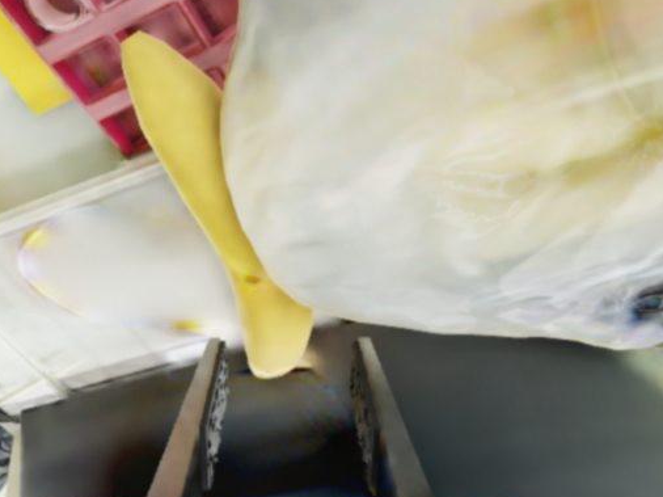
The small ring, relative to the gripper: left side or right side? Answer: left
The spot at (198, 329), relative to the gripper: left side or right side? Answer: left
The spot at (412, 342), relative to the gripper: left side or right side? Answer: right
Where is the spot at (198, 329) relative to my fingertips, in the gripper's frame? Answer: left 4.3 cm, down 1.4 cm, forward 5.7 cm
